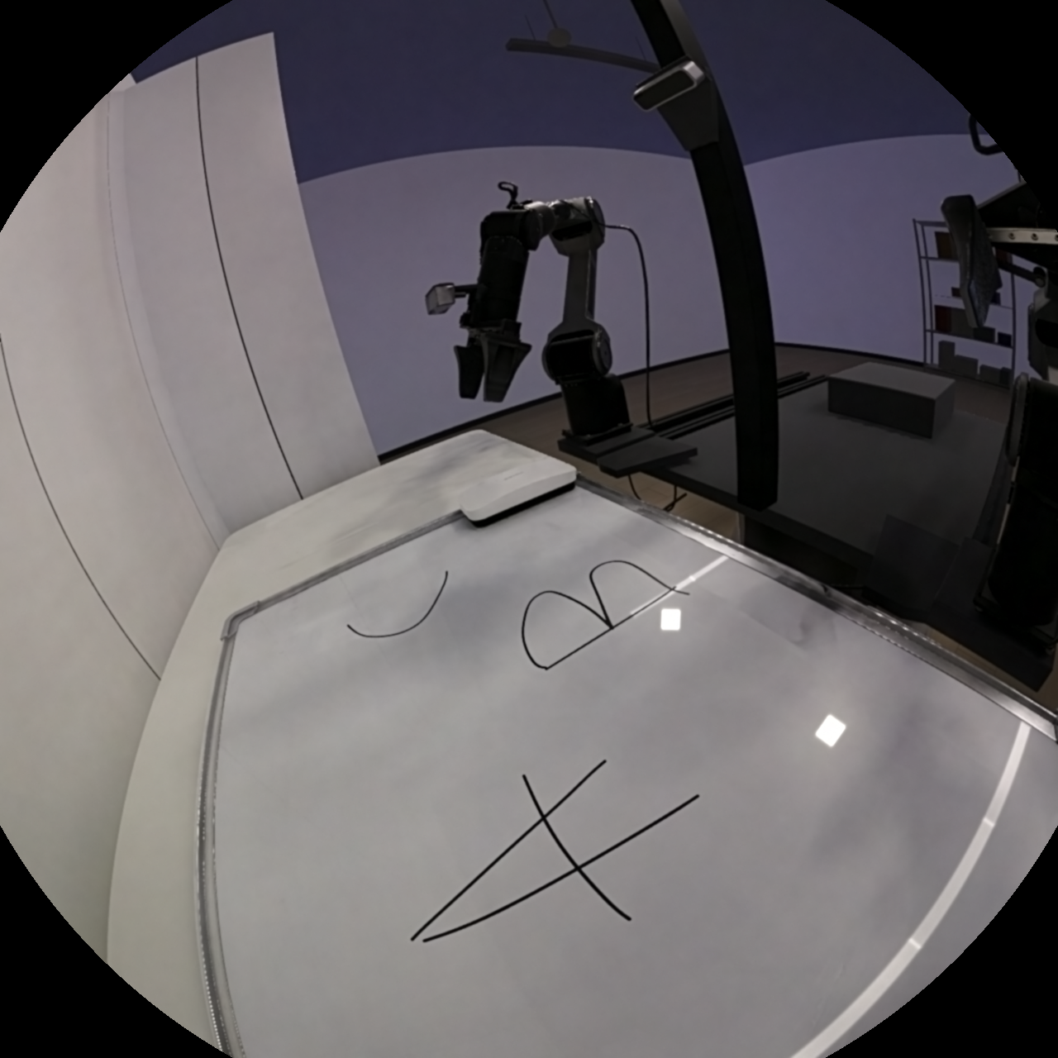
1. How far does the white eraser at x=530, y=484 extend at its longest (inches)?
around 5.1 inches
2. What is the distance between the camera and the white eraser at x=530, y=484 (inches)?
around 16.9 inches
